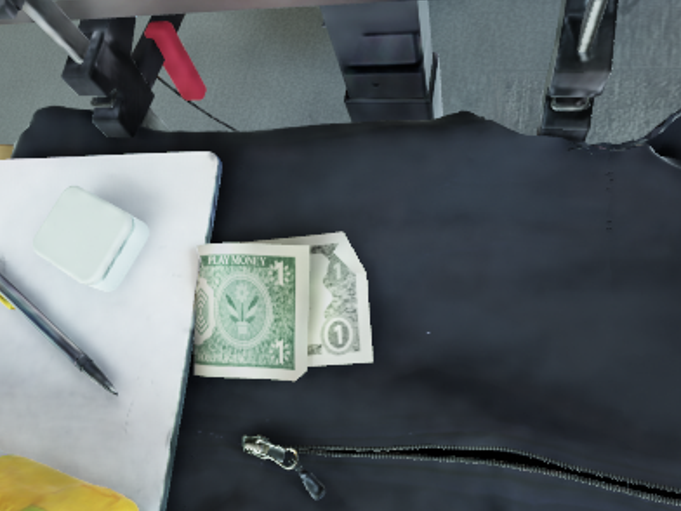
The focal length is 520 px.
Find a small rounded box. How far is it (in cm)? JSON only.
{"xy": [68, 233], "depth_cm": 27.9}
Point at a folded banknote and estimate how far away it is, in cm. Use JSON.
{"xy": [259, 299], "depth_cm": 25.6}
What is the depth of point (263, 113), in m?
1.196
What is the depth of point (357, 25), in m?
0.365
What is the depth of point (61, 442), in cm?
26.5
